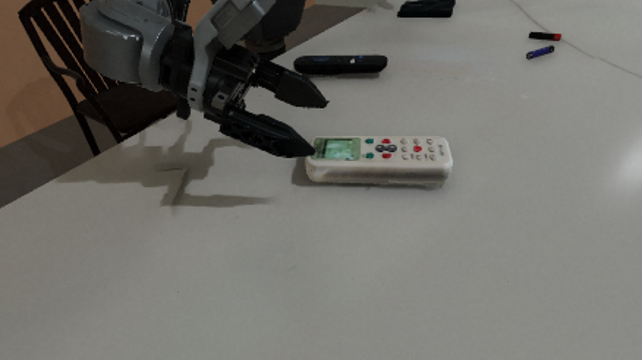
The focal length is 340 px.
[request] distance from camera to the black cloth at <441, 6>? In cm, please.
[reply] Approx. 73.7 cm
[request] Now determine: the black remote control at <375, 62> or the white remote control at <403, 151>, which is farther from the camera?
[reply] The black remote control
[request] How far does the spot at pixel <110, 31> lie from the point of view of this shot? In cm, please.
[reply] Approx. 25.2 cm
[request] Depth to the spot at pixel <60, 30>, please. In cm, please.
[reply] Approx. 135.4 cm
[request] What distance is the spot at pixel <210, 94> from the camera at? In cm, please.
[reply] Approx. 27.5 cm
